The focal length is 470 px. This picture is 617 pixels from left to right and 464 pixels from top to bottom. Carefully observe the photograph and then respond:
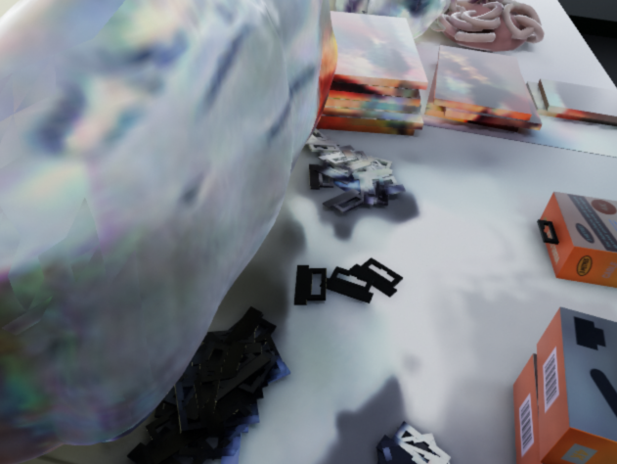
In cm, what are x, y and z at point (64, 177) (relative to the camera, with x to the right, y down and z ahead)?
(-9.3, -2.1, 18.3)

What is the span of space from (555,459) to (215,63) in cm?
30.8

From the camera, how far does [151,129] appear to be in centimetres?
20.1

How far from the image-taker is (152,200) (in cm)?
22.1

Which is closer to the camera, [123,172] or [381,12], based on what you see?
[123,172]

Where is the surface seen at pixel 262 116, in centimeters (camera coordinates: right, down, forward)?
(-3.0, -7.6, 31.2)

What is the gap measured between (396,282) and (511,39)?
80.7cm

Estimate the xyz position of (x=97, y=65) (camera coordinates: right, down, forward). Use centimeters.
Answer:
(-7.8, -6.1, 17.7)

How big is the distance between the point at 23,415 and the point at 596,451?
32.0cm

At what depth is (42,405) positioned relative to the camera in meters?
0.25

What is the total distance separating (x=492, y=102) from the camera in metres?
0.74

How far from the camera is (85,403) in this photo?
0.24m

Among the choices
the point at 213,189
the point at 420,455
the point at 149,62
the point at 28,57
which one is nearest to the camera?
the point at 28,57

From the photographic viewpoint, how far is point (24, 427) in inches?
10.19

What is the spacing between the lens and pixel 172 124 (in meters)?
0.21

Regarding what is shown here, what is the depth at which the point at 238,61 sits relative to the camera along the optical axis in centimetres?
27.4

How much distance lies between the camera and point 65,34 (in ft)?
0.57

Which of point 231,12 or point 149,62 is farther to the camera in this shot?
point 231,12

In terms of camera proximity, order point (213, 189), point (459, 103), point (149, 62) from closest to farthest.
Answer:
point (149, 62), point (213, 189), point (459, 103)

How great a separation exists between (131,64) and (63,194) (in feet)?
0.19

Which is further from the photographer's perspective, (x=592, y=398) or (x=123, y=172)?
(x=592, y=398)

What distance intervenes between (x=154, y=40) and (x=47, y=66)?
4.4 cm

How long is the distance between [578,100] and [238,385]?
763mm
